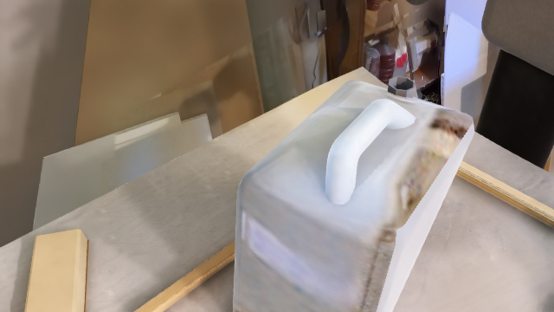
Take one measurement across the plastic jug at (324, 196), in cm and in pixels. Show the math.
True size ~ 15.8 cm
Edges: (255, 164), (424, 242)
Apparent size = sqrt((424 - 255)**2 + (242 - 164)**2) = 186 px
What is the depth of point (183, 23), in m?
1.235
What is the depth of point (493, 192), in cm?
66.3
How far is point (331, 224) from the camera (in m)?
0.384
